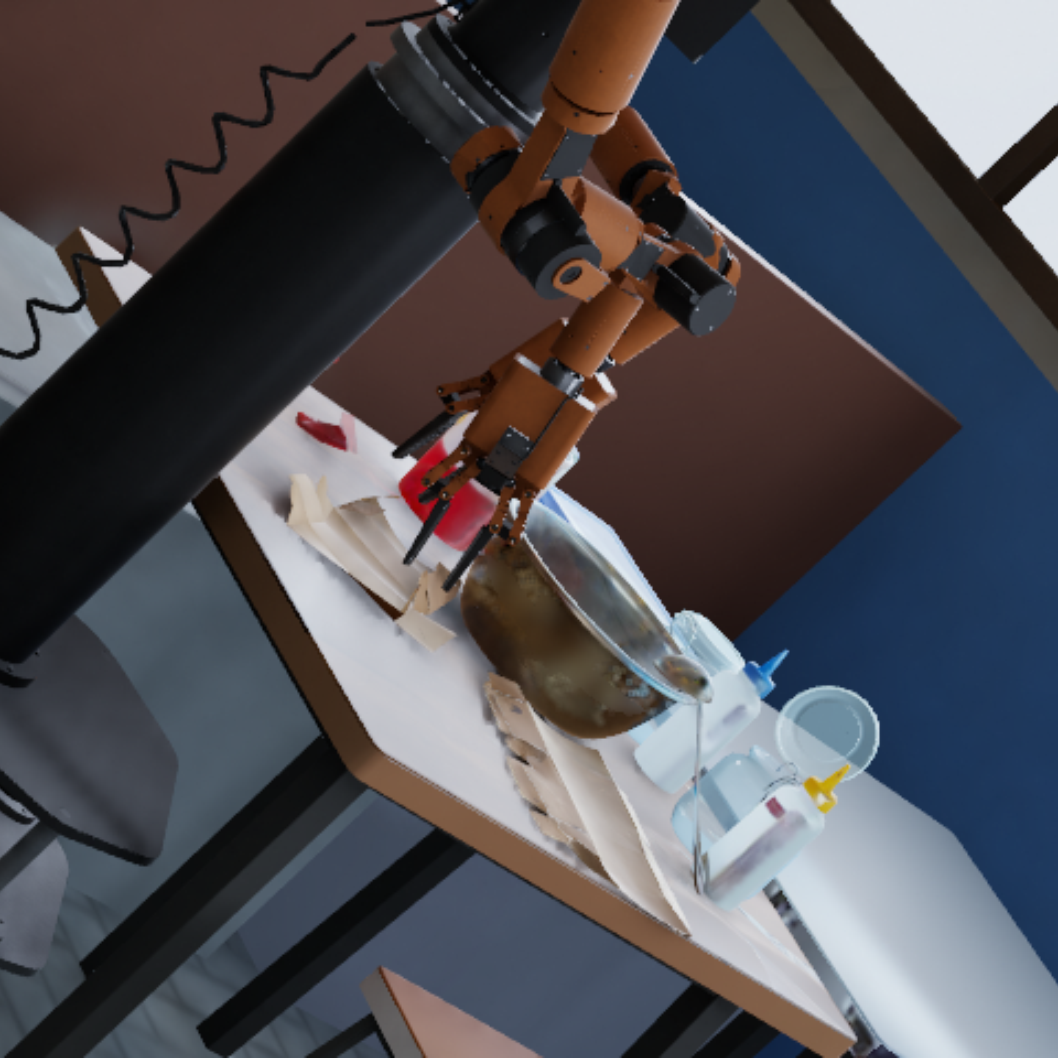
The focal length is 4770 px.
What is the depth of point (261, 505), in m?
4.072
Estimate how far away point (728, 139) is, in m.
6.187
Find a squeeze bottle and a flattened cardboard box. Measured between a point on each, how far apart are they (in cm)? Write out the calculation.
Squeeze bottle: pixel (746, 849), depth ~ 425.4 cm
Flattened cardboard box: pixel (382, 563), depth ~ 423.6 cm
Offset across the image ~ 41.3 cm
Depth offset = 425.4 - 423.6 = 1.8 cm
Total distance = sqrt(offset across the image**2 + depth offset**2) = sqrt(41.3**2 + 1.8**2) = 41.3 cm
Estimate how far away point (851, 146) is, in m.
6.068
